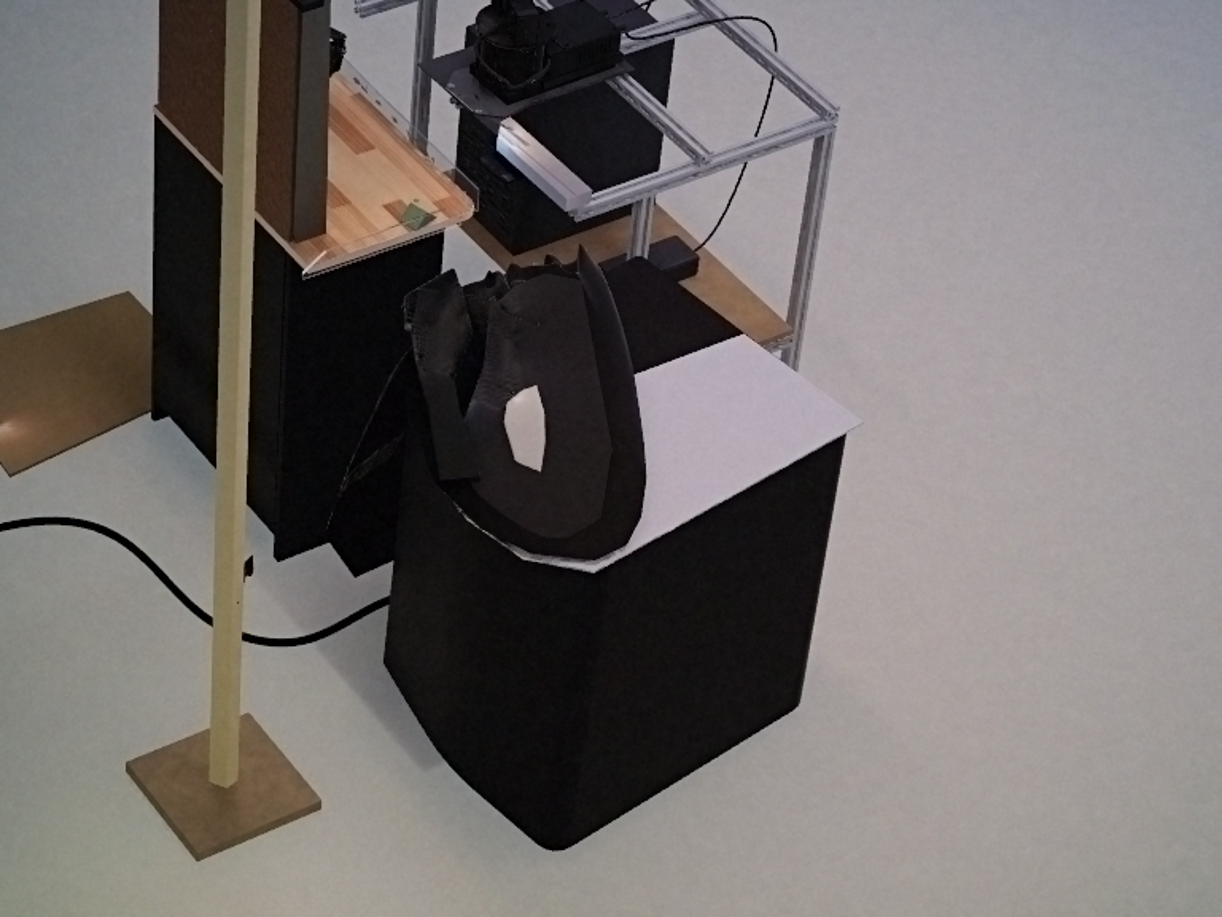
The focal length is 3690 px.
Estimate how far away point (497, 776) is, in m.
4.62
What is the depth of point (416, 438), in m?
4.56
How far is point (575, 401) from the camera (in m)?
4.43
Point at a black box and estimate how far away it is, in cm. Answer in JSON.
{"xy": [611, 694], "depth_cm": 448.0}
